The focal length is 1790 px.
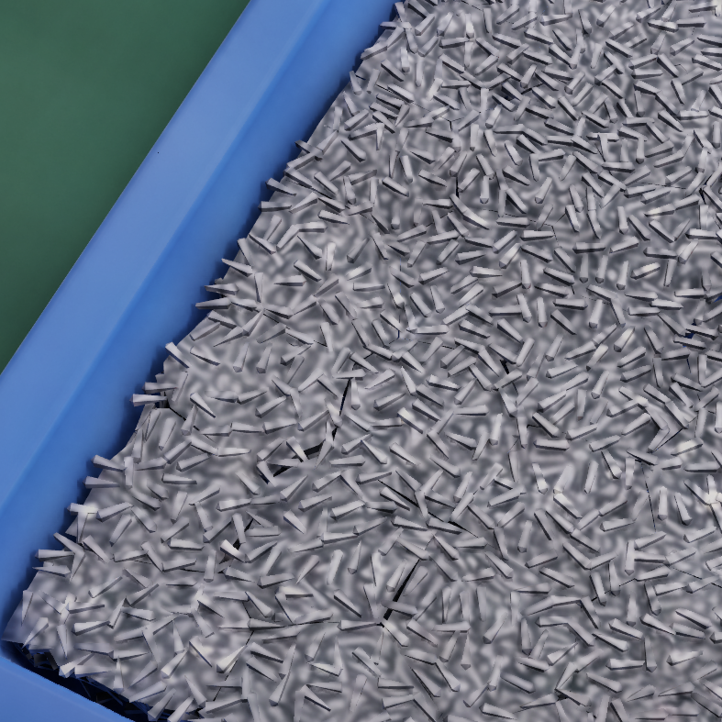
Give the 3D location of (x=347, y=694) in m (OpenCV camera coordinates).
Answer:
(-0.002, 0.052, 0.281)

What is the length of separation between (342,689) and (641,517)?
0.201ft

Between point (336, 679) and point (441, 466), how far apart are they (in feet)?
0.143

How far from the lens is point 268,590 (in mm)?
293

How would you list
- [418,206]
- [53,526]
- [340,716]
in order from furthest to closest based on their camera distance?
1. [418,206]
2. [53,526]
3. [340,716]

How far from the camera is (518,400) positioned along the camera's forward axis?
311 millimetres

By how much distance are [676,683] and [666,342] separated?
64 millimetres

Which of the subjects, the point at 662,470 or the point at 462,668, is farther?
the point at 662,470

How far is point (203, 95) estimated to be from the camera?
32.2cm

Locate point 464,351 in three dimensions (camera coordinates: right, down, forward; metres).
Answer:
(0.018, -0.002, 0.318)

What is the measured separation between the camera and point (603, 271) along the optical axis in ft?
1.068

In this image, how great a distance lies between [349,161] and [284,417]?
0.054 meters

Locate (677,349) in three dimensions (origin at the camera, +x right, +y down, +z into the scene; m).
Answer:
(0.057, -0.002, 0.322)

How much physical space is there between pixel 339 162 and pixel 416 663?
0.100m

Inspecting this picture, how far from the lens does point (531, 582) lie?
296mm

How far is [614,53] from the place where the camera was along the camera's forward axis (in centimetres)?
35.5

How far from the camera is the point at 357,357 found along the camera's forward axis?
0.319 meters

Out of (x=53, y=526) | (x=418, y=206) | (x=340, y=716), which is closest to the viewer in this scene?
(x=340, y=716)

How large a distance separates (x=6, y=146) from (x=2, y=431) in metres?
0.083

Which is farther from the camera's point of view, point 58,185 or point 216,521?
point 58,185

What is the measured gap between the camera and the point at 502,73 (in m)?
0.353

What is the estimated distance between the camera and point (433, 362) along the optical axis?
318 mm
